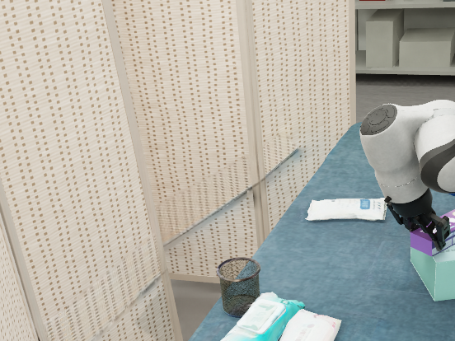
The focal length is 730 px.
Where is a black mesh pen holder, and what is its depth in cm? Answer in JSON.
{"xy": [237, 273], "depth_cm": 155.1}
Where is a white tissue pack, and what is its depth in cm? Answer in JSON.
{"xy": [361, 212], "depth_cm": 179.9}
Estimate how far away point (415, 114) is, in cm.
123.7
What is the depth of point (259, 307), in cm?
145.5
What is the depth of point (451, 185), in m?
1.188
